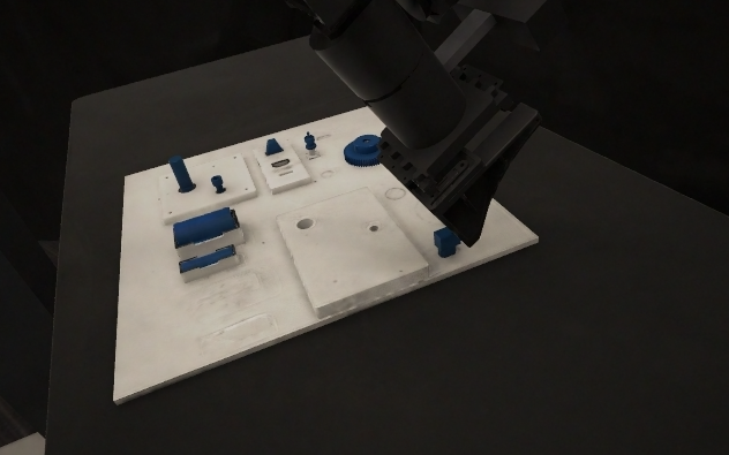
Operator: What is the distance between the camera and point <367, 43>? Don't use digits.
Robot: twenty-eight centimetres
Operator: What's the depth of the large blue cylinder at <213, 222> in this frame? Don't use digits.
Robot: forty-nine centimetres
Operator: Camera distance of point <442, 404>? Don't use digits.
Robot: thirty-three centimetres
